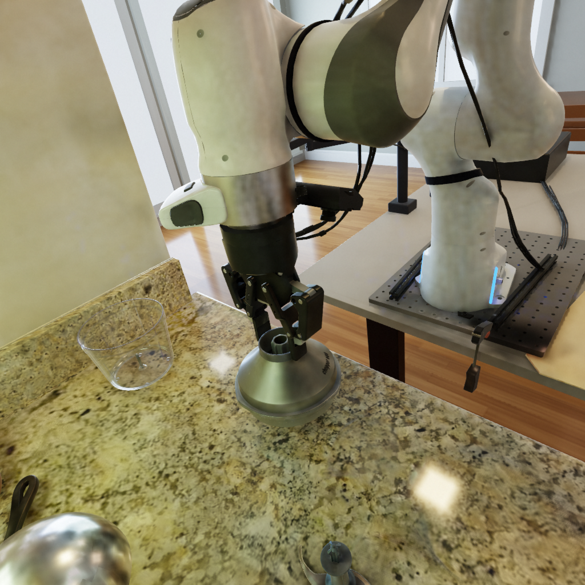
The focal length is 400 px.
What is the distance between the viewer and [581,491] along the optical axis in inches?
16.47

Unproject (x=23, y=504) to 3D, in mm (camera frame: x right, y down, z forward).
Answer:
(-316, 249, 467)

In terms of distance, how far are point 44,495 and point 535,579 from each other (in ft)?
1.832

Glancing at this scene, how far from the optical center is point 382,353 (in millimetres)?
1088

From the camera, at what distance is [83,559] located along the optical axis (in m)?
0.206

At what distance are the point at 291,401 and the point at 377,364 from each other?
2.348ft

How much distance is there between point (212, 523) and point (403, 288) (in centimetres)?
57.5

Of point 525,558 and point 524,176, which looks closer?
point 525,558

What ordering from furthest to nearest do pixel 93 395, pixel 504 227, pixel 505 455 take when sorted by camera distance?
pixel 504 227
pixel 93 395
pixel 505 455

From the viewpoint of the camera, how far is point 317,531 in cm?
42.3

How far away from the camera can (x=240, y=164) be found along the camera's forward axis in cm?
33.2

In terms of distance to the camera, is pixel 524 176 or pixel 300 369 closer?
pixel 300 369

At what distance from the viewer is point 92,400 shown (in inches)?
25.36

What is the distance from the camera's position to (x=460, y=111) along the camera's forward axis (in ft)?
1.984

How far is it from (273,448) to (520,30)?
0.656 m

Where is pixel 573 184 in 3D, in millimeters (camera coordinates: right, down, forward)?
(872, -335, 1232)

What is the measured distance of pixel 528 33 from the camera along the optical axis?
1.820 feet

